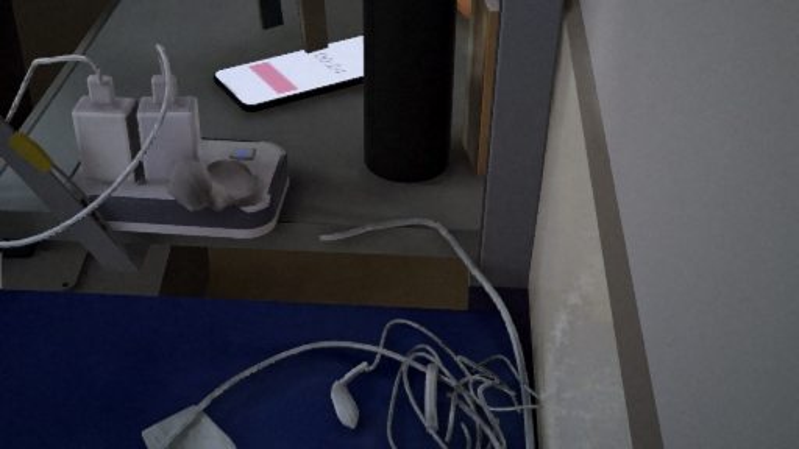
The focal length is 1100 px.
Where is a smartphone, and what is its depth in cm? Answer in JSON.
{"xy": [340, 74], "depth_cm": 94.8}
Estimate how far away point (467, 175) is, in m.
0.831
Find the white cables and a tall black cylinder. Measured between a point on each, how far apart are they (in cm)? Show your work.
White cables: pixel (422, 222), depth ≈ 77.2 cm
Tall black cylinder: pixel (417, 152), depth ≈ 80.3 cm
Gap across the image ≈ 5.1 cm
Depth gap = 80.3 − 77.2 = 3.1 cm
Distance = √(gap across the image² + depth gap²) = √(5.1² + 3.1²) = 6.0 cm
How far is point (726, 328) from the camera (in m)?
0.278
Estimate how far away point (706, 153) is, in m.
0.310
